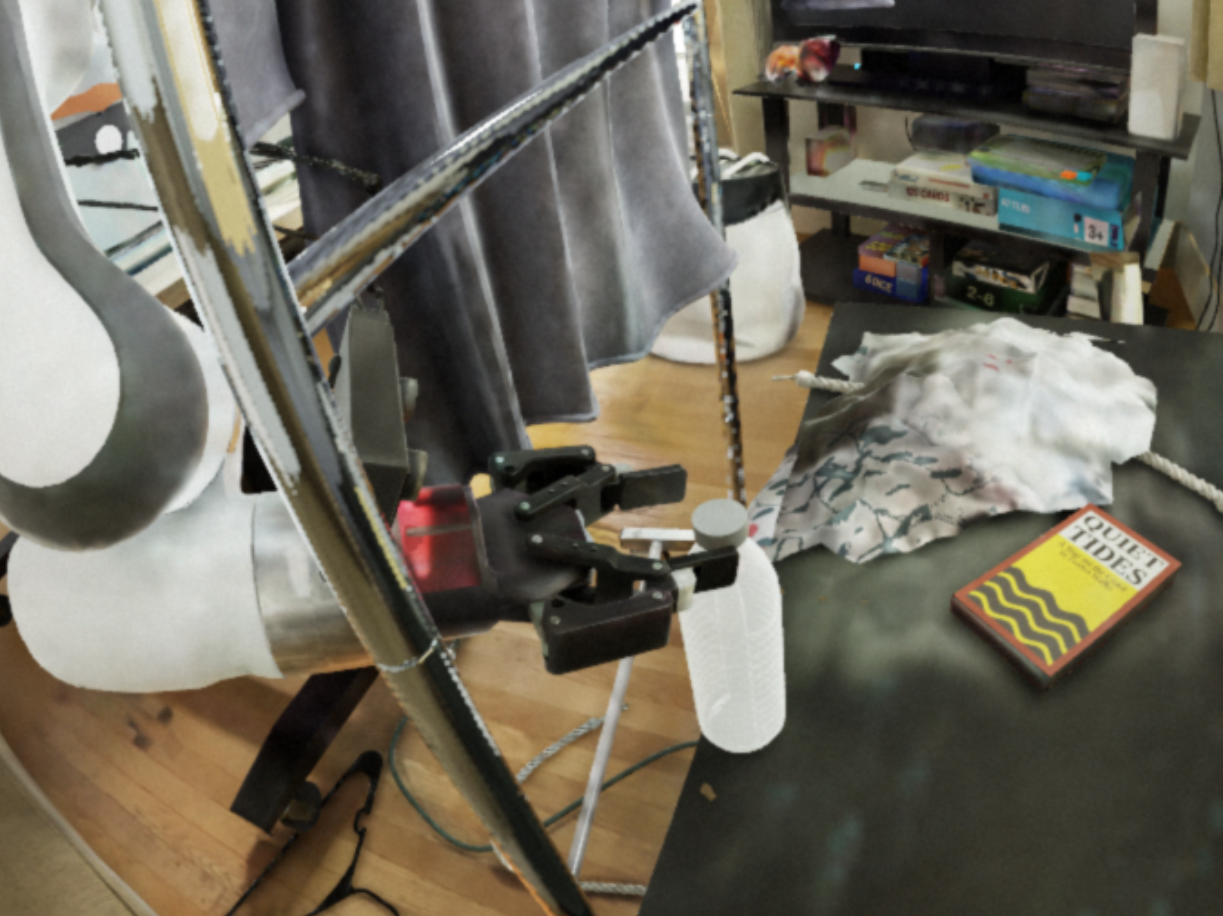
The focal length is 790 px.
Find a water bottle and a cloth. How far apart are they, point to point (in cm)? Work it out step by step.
Water bottle: at (737, 650), depth ≈ 43.7 cm
Cloth: at (1062, 428), depth ≈ 67.4 cm
Gap in the image plane ≈ 33.9 cm
Depth gap = 67.4 − 43.7 = 23.7 cm
Straight-line distance = √(gap in the image plane² + depth gap²) = √(33.9² + 23.7²) = 41.4 cm
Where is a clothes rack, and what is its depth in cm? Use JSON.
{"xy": [175, 100], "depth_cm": 13.4}
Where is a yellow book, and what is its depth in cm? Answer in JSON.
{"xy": [1069, 597], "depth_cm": 55.8}
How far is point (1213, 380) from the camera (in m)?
0.798
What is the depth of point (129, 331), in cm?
21.2
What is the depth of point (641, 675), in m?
1.124
